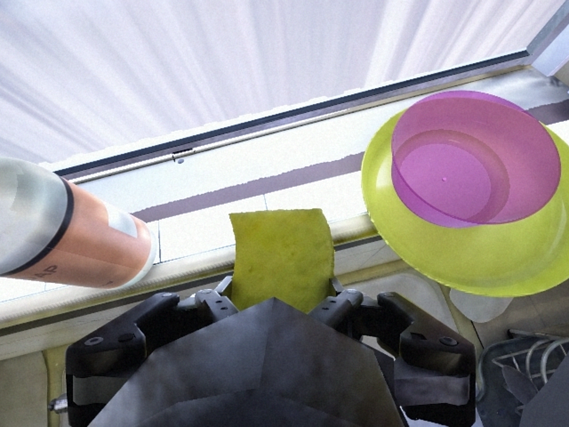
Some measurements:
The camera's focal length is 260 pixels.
At what distance from the camera does the soap bottle @ x=29, y=236 appear? Round it. 0.14 m
At what distance from the camera does the pink bowl @ x=446, y=149 appear? Round it. 0.25 m
At what distance from the camera does the spot at pixel x=381, y=138 appear? Round it. 0.25 m
